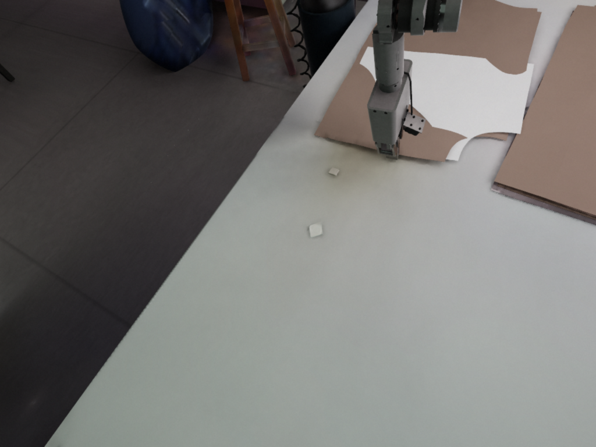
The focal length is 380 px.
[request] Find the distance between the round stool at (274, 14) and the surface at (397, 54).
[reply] About 1628 millimeters.
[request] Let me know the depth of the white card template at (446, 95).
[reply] It's 811 millimeters away.
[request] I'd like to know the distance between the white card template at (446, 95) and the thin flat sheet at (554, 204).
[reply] About 315 millimeters apart.
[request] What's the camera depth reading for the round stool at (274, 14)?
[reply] Roughly 1883 millimeters from the viewpoint.
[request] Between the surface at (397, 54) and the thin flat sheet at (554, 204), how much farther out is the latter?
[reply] Approximately 151 millimeters.
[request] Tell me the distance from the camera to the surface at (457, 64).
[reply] That's 851 millimeters.
